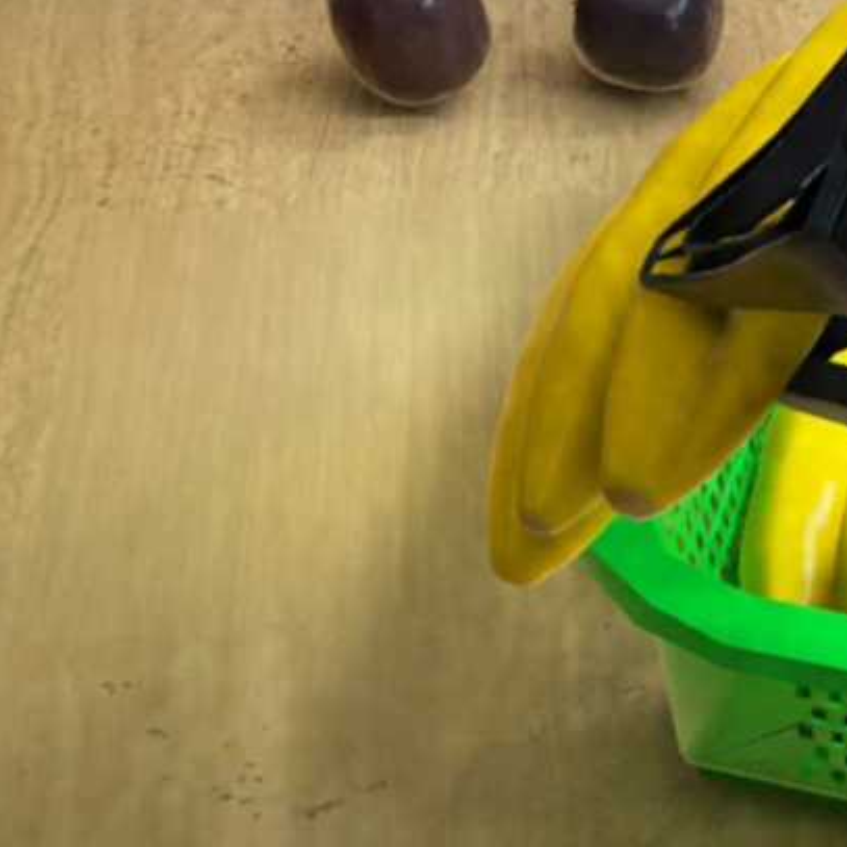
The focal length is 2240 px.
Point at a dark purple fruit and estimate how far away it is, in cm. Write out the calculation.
Pixel: (440, 30)
Opposite edges: (339, 49), (482, 1)
Apparent span = √((482 - 339)² + (49 - 1)²) = 151 px
Real span ≈ 5.8 cm
Distance = focal length × real span / apparent span = 2240 × 5.8 / 151 = 86.0 cm
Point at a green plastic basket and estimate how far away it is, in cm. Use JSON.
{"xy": [756, 716], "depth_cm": 57.1}
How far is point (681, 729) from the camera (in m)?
0.59
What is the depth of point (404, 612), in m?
0.67
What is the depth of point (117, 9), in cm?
95.5
